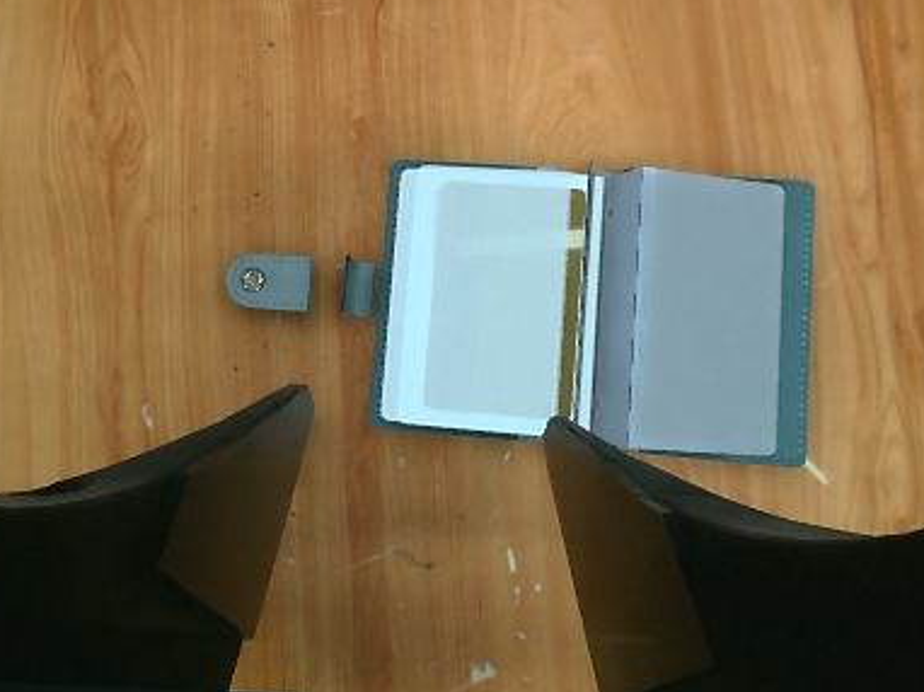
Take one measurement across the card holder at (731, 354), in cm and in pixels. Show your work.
Physical size: about 15.6 cm
Opposite edges: (380, 286), (810, 325)
Size in the image = sqrt((810 - 380)^2 + (325 - 286)^2) = 432 px
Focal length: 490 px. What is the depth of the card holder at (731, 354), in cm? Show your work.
Depth = focal length * physical size / size in the image = 490 * 15.6 / 432 = 17.7 cm
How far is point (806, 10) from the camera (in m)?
0.187
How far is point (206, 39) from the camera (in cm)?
20.4
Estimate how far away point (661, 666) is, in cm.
8.0
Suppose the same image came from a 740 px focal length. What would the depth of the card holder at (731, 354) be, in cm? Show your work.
Depth = focal length * physical size / size in the image = 740 * 15.6 / 432 = 26.7 cm
